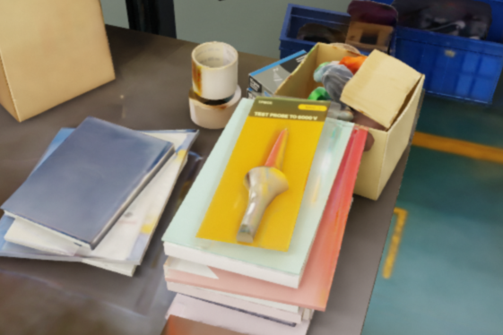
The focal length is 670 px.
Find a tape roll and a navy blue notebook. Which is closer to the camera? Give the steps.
Tape roll: pixel (216, 75), depth: about 121.1 cm
Navy blue notebook: pixel (93, 205), depth: about 105.2 cm
Depths: 105.2 < 121.1
Answer: navy blue notebook
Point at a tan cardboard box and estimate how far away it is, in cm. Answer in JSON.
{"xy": [383, 88], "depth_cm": 109.7}
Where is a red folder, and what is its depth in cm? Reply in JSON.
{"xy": [306, 292], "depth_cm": 85.4}
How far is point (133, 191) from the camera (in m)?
1.067
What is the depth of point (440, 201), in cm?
224.9
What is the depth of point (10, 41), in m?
1.149
